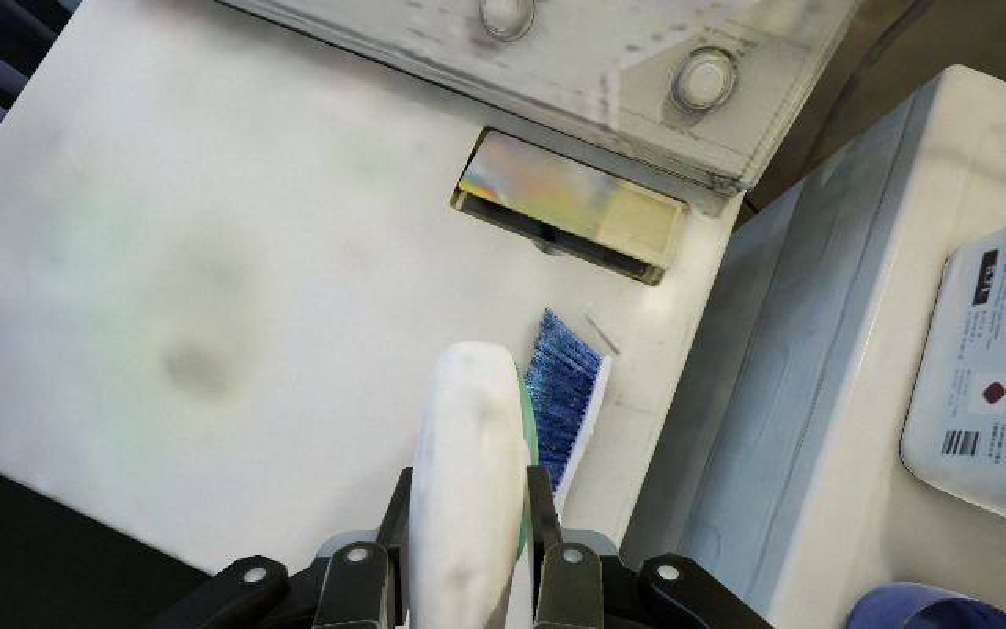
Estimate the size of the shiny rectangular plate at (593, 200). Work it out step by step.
Real size ≈ 21.6 cm
Edge pixels: (473, 158), (678, 238)
Size in pixels = √((678 − 473)² + (238 − 158)²) = 220 px
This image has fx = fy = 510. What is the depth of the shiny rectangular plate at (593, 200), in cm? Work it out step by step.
Distance = focal length × real size / size in pixels = 510 × 21.6 / 220 = 50.1 cm
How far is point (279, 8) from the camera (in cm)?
50.4
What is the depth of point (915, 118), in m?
0.468
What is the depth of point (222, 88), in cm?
54.6
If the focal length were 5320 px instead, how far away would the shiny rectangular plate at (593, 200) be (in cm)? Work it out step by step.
Distance = focal length × real size / size in pixels = 5320 × 21.6 / 220 = 522.3 cm
